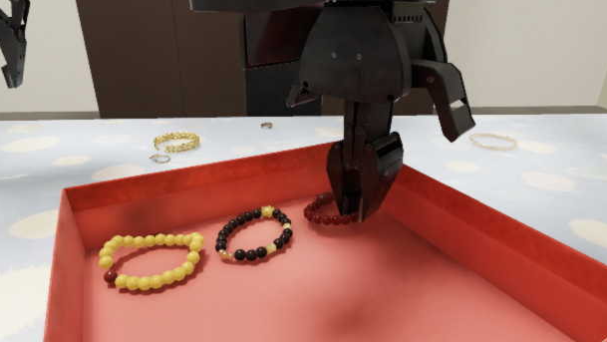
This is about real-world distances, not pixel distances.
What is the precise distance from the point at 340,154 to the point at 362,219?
5.3 centimetres

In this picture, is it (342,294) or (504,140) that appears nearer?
(342,294)

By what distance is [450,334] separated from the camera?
8.06 inches

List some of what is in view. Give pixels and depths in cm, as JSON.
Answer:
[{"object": "yellow bead bracelet", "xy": [123, 279], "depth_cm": 22.9}, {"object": "gold braided cuff bangle", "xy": [185, 137], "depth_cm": 50.3}, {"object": "red bead bracelet", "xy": [323, 196], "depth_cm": 32.7}, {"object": "black bead bracelet", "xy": [226, 229], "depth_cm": 28.4}]

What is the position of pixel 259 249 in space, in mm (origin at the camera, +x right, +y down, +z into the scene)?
(-30, 55, 259)

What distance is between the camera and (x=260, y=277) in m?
0.25

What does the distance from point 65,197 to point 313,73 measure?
0.18 m

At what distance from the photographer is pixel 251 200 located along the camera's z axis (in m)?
0.32

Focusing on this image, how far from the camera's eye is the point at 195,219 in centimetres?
30.5

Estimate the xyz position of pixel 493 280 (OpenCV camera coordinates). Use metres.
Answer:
(0.122, 0.070, 0.241)

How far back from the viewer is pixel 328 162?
27.9 centimetres

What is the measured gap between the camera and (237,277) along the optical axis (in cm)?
24.5

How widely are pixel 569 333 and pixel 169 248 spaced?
0.25 m

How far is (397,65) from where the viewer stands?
8.09 inches

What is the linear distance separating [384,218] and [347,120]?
10.3cm

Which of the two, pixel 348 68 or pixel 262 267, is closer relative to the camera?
pixel 348 68

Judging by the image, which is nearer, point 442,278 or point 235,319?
point 235,319

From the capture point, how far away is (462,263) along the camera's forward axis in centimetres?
26.1
